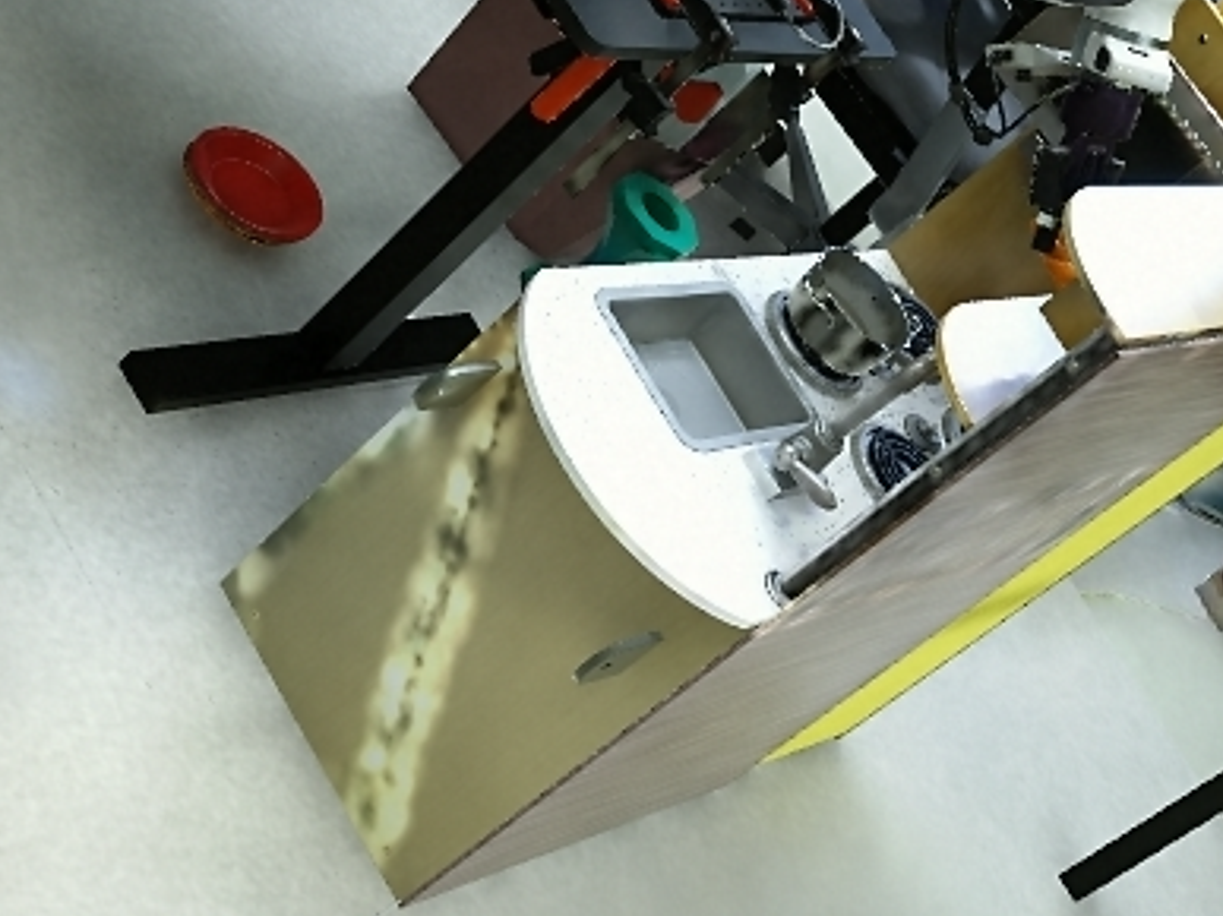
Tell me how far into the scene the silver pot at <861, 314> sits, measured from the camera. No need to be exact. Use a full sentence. Along the camera's viewing axis, the silver pot at <861, 314> is 2.6 m out.
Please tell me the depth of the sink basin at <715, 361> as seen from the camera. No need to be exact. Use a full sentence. Looking through the camera, the sink basin at <715, 361> is about 2.5 m away.
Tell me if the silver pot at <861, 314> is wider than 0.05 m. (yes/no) yes
